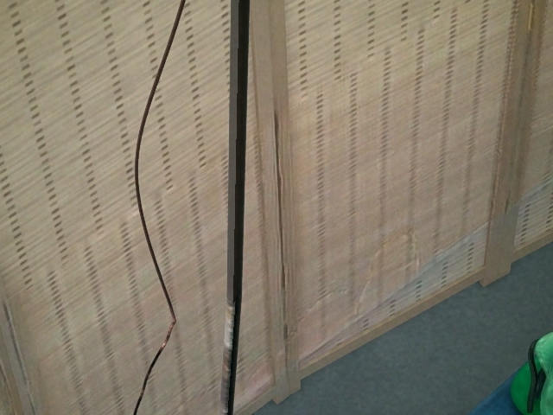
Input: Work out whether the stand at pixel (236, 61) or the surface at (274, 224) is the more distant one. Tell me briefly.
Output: The more distant is the surface at (274, 224).
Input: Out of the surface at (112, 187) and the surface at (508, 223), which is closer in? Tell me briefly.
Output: the surface at (112, 187)
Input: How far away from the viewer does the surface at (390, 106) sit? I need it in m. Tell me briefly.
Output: Around 2.50 meters.
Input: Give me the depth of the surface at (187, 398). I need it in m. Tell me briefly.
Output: Approximately 2.67 meters.
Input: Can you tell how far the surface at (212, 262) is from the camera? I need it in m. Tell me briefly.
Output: Somewhere near 2.46 meters.
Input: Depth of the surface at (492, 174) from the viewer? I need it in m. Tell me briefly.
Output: Estimated at 2.82 meters.
